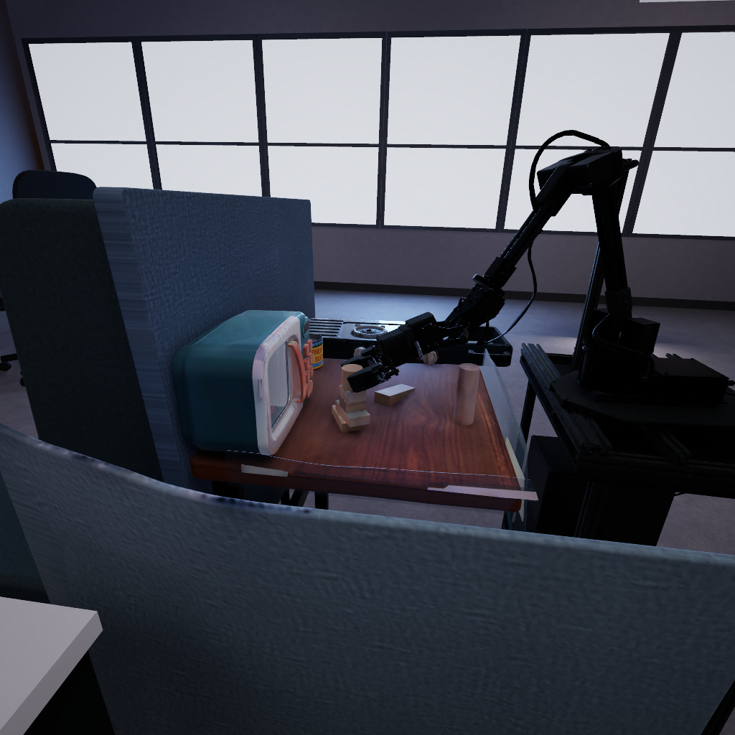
If I'm looking through this camera, how far away is pixel column 258, row 303?
about 712mm
What's the depth of the tall cylinder at column 471, row 380 in this frame?
about 590mm
The long wooden wedge block at column 387, row 400 is how far from the camera?
about 664mm
